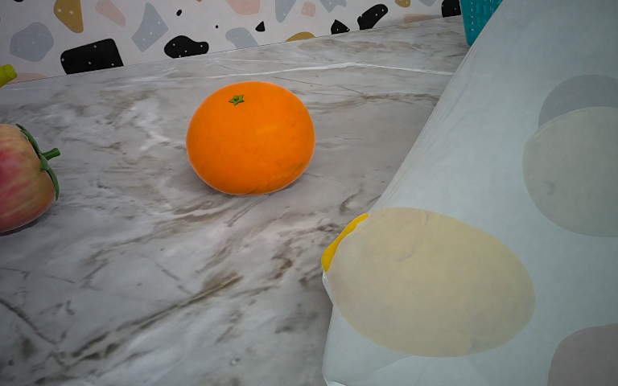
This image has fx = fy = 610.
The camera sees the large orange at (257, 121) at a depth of 33 cm.
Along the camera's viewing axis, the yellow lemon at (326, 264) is 23 cm out.
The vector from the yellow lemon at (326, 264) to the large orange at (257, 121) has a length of 12 cm.
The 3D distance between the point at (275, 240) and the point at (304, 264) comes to 3 cm.
